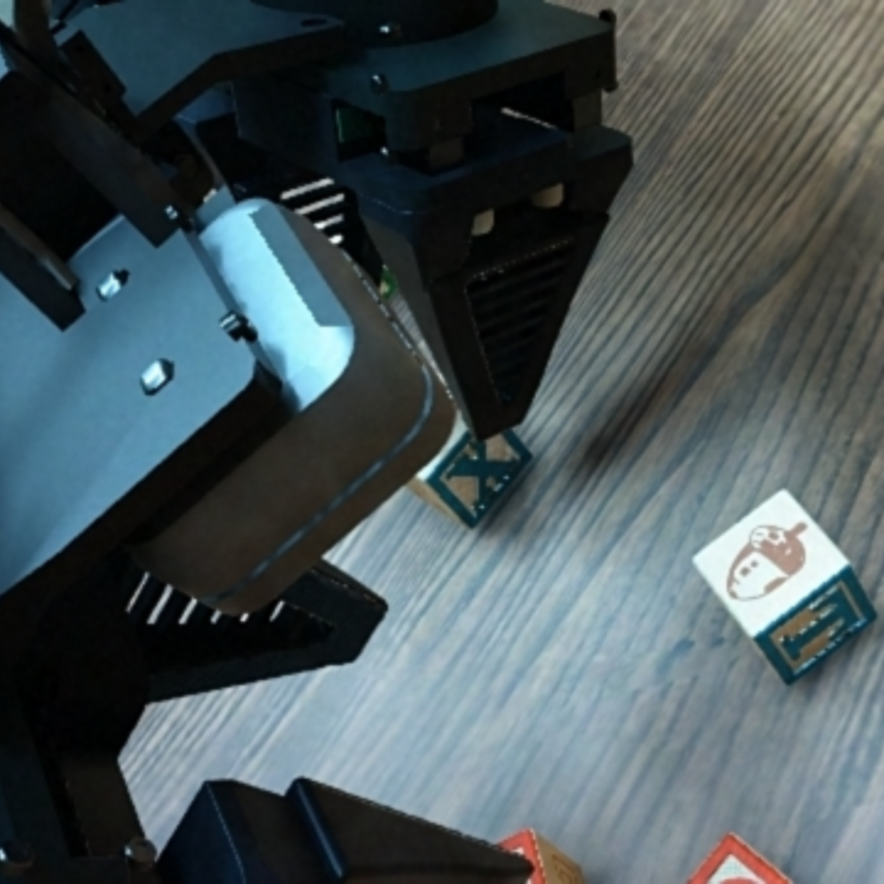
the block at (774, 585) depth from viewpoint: 36.1 centimetres
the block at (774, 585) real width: 3.0 centimetres
